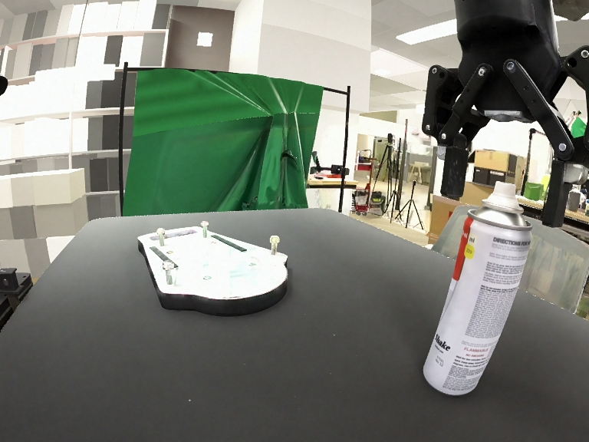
From the lens, the white plate at (x=212, y=260) is about 37.3 centimeters away.
As the crow flies, the white plate at (x=212, y=260) to point (x=508, y=30) is 39.3 centimeters.
The distance between the lens and point (x=460, y=316) is 17.0 centimeters.
